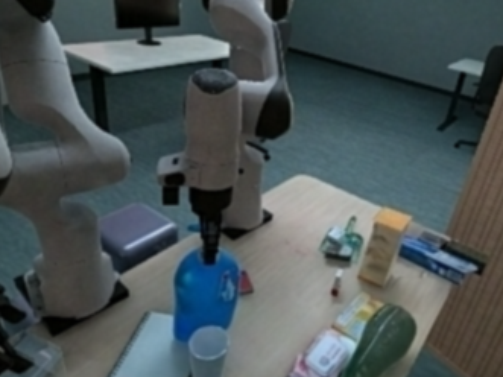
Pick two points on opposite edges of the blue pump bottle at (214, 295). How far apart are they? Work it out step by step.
Real size ~ 12.7 cm
Opposite edges: (175, 294), (238, 296)
Size in the image = sqrt((238 - 175)**2 + (296 - 294)**2) = 63 px
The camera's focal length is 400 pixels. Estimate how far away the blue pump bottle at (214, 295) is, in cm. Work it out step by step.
Depth = focal length * real size / size in the image = 400 * 12.7 / 63 = 80.6 cm
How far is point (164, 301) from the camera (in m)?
0.970
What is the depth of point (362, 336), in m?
0.870
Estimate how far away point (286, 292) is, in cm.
104.9
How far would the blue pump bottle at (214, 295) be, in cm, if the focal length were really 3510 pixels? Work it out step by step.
Depth = focal length * real size / size in the image = 3510 * 12.7 / 63 = 707.6 cm
